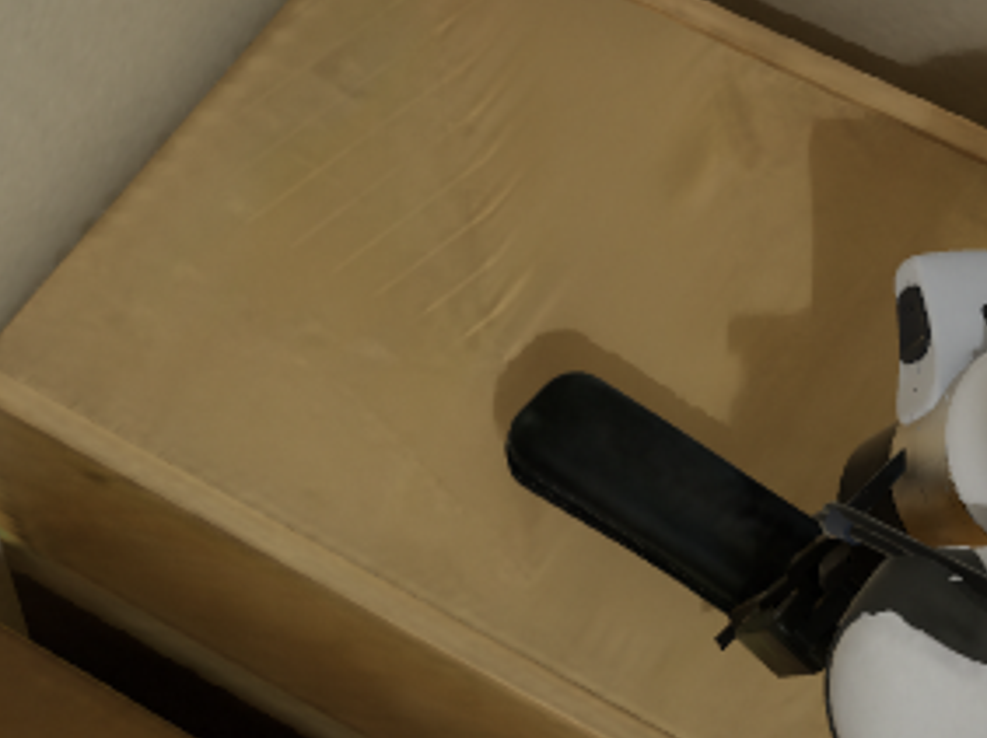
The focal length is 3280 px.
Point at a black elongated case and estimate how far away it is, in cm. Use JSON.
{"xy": [722, 550], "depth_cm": 140.1}
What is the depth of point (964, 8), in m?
1.738
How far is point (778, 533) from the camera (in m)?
1.407
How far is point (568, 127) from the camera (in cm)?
164.4
